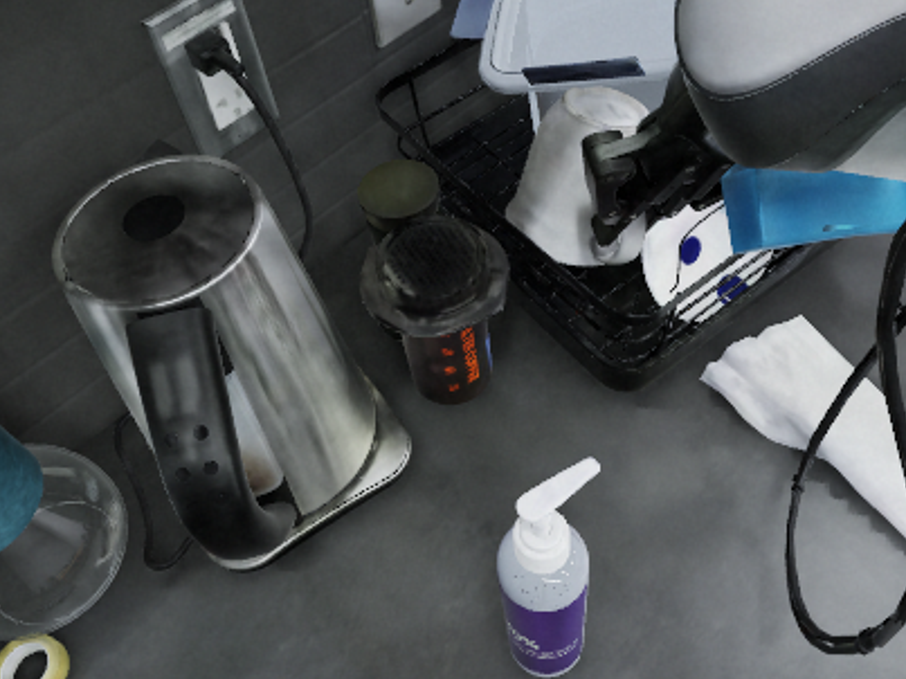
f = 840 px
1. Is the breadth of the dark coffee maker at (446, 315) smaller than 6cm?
No
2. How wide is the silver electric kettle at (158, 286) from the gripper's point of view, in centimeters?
About 12.7cm
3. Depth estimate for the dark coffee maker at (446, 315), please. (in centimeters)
About 54.6cm
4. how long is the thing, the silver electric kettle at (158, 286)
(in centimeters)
About 24.7cm
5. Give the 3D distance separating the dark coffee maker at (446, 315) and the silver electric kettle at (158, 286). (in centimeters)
About 18.9cm
